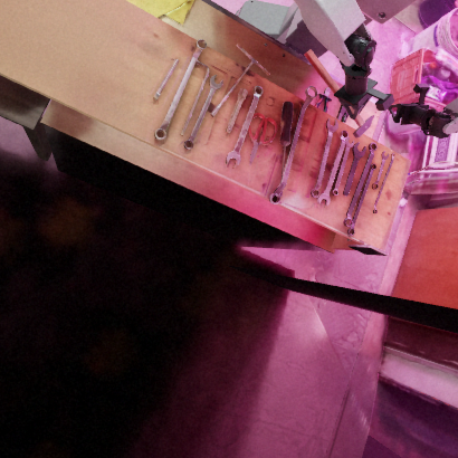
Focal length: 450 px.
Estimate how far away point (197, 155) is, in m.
1.158
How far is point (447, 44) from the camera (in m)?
2.776
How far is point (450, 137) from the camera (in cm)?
274.6
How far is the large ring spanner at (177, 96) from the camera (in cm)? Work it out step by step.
Actual span: about 29.8 cm
Endpoints: (157, 140), (203, 40)
Span in the image = sqrt((203 - 157)^2 + (140 - 40)^2) = 110 px
Depth = focal length * actual span / span in the image = 450 * 29.8 / 110 = 121.9 cm
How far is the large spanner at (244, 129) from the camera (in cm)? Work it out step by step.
Actual span: about 21.7 cm
Endpoints: (233, 158), (261, 88)
Span in the image = sqrt((261 - 233)^2 + (158 - 88)^2) = 75 px
Depth = focal length * actual span / span in the image = 450 * 21.7 / 75 = 130.2 cm
